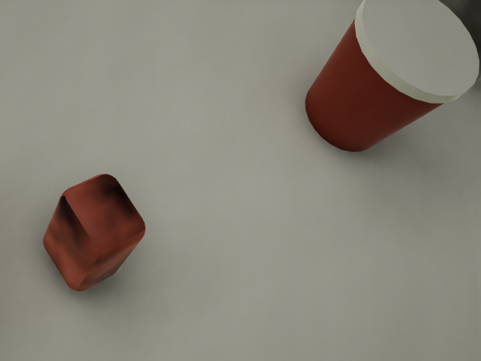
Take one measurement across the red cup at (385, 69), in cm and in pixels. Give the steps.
Real span ≈ 4.8 cm
Edges: (355, 16), (414, 121)
Apparent span = √((414 - 355)² + (121 - 16)²) = 120 px
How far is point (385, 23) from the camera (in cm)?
24.4
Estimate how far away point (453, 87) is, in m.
0.241
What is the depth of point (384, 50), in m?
0.238
